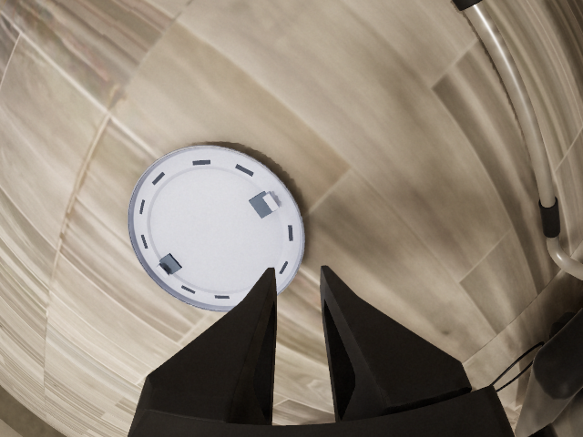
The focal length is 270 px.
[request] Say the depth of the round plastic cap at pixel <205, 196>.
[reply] Roughly 14.7 cm from the viewpoint.
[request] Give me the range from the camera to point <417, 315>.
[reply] 19.3 cm, roughly.
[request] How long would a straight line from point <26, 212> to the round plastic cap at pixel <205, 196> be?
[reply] My estimate is 18.1 cm.
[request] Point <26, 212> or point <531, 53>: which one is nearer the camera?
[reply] The nearer one is point <531, 53>.
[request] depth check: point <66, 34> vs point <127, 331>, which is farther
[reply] Point <127, 331> is more distant.
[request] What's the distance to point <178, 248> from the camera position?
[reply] 16.0 cm, roughly.
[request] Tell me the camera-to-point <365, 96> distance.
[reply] That's 12.9 cm.
